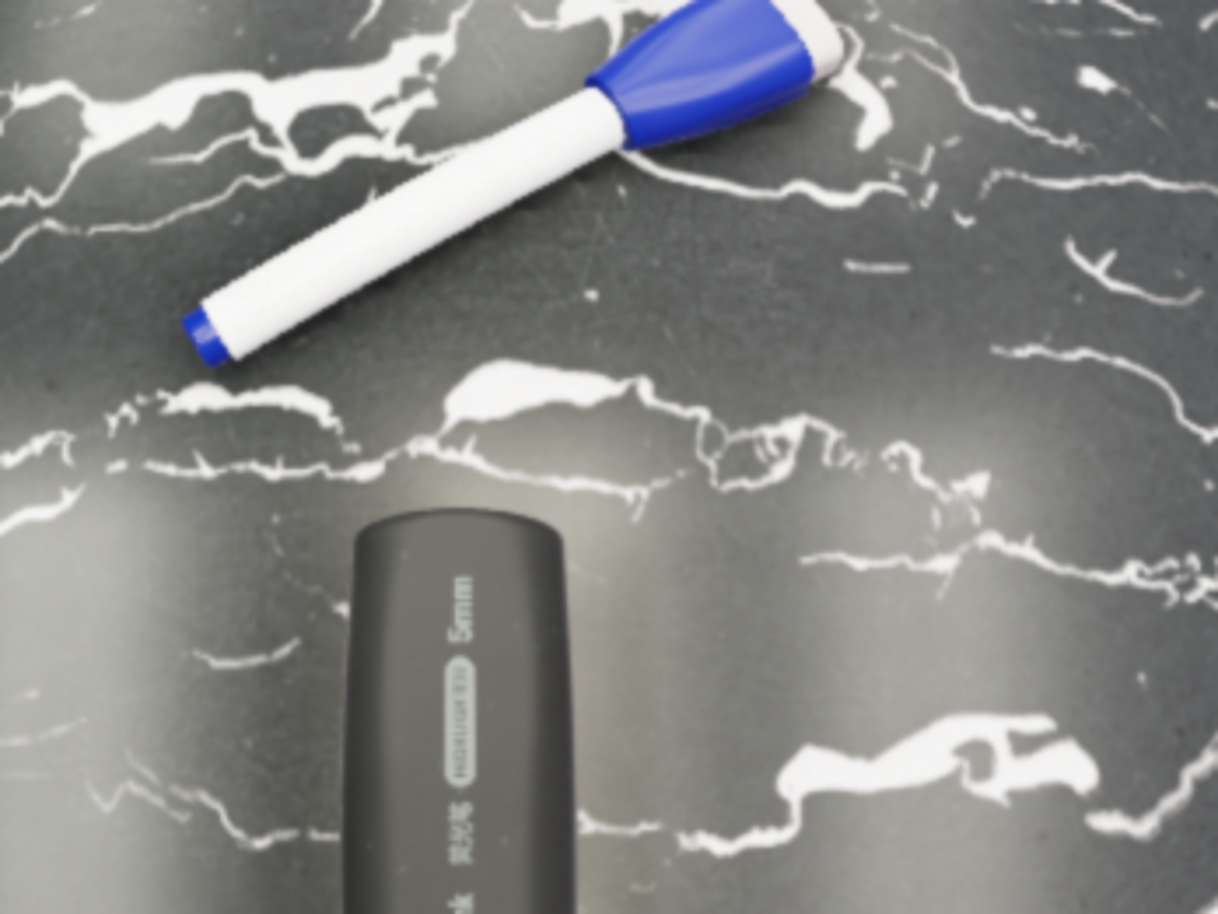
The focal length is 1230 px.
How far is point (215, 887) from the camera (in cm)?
17.3
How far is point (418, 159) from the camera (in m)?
0.184
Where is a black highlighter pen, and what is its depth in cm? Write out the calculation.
Location: (449, 740)
Edges: (339, 845), (576, 842)
Apparent size = √((576 − 339)² + (845 − 842)²) = 237 px
Physical size ≈ 2.6 cm
Depth = focal length × physical size ÷ apparent size = 1230 × 2.6 ÷ 237 = 13.5 cm
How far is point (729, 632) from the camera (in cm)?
17.9
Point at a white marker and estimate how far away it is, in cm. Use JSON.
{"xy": [407, 222], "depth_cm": 17.2}
